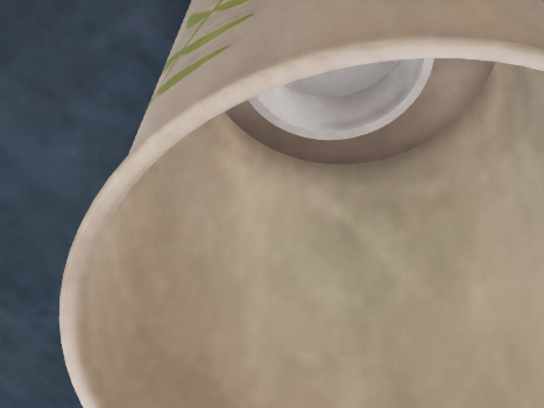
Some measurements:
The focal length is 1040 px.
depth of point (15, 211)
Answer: 20.6 cm
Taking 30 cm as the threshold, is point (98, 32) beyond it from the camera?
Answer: No
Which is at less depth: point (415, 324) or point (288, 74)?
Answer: Point (288, 74)
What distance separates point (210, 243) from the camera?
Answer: 16.3 cm
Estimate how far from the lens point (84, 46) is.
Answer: 18.6 cm
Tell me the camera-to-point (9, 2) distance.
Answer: 18.1 cm
